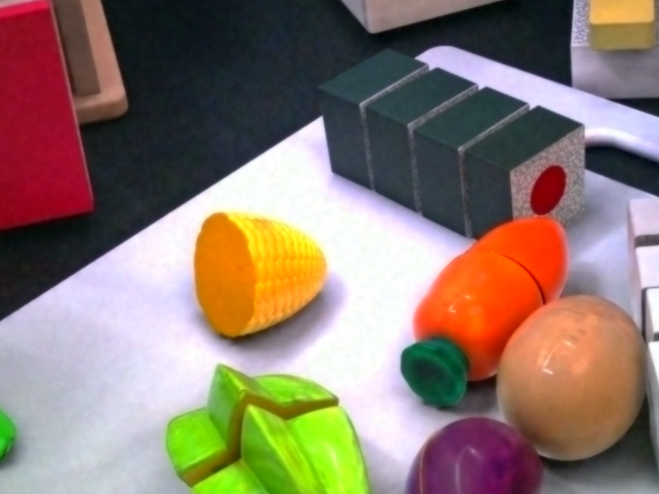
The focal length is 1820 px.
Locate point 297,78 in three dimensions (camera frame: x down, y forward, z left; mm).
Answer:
(-70, 750, 13)

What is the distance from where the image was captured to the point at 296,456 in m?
0.487

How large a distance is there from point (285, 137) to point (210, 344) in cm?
14.1

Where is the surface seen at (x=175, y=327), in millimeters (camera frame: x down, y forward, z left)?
(27, 605, 51)

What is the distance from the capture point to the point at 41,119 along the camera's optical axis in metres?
0.639

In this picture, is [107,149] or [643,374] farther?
[107,149]

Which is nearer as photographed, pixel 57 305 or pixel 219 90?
pixel 57 305

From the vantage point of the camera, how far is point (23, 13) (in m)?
0.615

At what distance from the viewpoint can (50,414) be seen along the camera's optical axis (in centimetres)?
57.4

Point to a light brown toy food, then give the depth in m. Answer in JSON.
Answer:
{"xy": [551, 372], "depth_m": 0.503}

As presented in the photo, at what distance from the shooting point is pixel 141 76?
0.766 meters

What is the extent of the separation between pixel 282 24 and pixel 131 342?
0.232m

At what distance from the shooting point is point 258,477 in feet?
1.626

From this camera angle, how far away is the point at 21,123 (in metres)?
0.638

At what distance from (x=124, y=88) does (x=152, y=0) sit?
0.257 feet

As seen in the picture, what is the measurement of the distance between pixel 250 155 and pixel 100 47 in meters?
0.106

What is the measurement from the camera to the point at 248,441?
49.5 cm

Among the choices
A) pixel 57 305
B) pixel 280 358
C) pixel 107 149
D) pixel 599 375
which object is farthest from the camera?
pixel 107 149

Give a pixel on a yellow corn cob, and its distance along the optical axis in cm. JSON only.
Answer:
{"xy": [271, 258], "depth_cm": 57.8}
